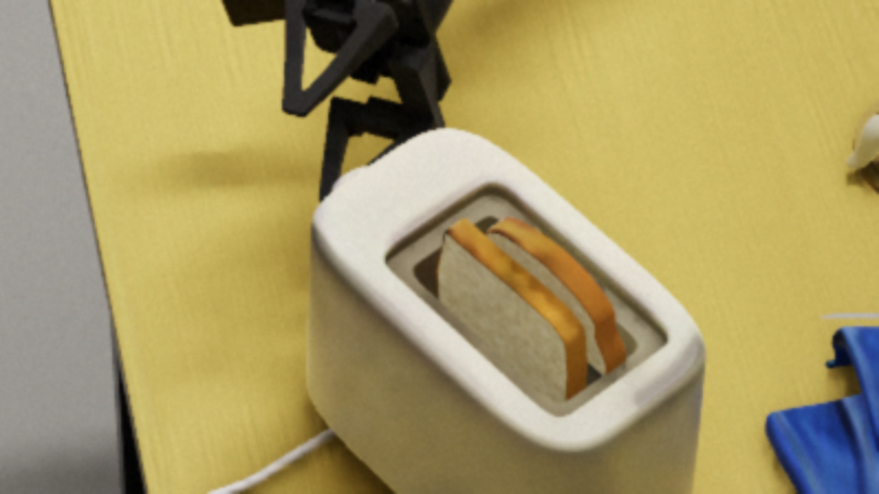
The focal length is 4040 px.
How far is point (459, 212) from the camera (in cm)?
226.3
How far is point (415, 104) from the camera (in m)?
2.367
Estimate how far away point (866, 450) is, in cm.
232.8
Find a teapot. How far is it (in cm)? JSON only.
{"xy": [869, 144], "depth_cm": 245.2}
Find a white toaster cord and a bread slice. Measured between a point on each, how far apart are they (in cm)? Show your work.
White toaster cord: at (298, 450), depth ~ 234.1 cm
Bread slice: at (543, 261), depth ~ 216.7 cm
Offset across the image ~ 17.5 cm
Depth offset = 234.1 - 216.7 = 17.4 cm
Distance = sqrt(offset across the image**2 + depth offset**2) = sqrt(17.5**2 + 17.4**2) = 24.7 cm
